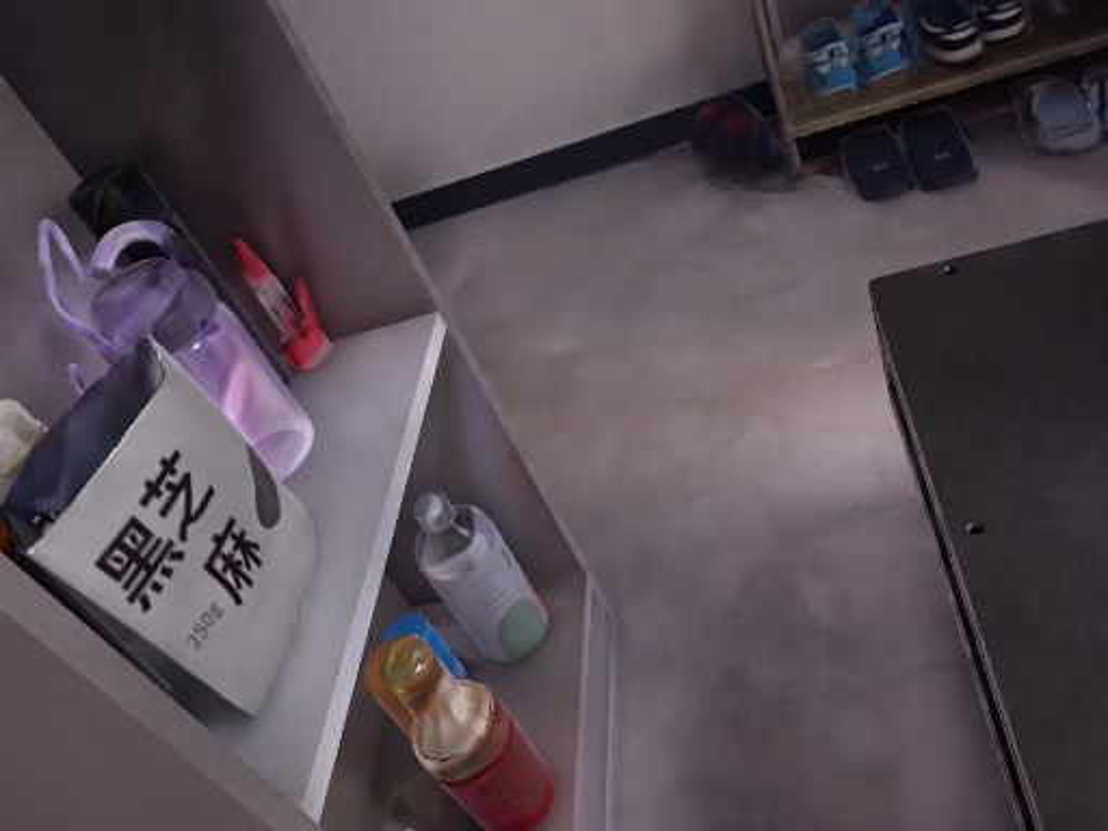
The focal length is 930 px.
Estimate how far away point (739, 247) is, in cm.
157.3
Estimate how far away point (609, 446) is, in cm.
132.7
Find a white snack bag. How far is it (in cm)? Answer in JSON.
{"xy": [102, 507], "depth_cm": 47.8}
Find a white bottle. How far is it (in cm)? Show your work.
Pixel: (496, 581)
Endpoints: (448, 607), (517, 562)
Apparent size = sqrt((517 - 448)^2 + (607 - 562)^2) = 82 px
True size ≈ 8.2 cm
Depth = focal length * true size / apparent size = 930 * 8.2 / 82 = 93.0 cm
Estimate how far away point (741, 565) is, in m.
1.092
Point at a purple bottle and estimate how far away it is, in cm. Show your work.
Pixel: (148, 286)
Endpoints: (95, 252), (303, 460)
Apparent size = sqrt((303 - 95)^2 + (460 - 252)^2) = 294 px
True size ≈ 20.3 cm
Depth = focal length * true size / apparent size = 930 * 20.3 / 294 = 64.2 cm
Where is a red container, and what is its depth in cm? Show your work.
Pixel: (496, 786)
Endpoints: (469, 814), (538, 753)
Apparent size = sqrt((538 - 469)^2 + (814 - 753)^2) = 92 px
True size ≈ 7.8 cm
Depth = focal length * true size / apparent size = 930 * 7.8 / 92 = 78.8 cm
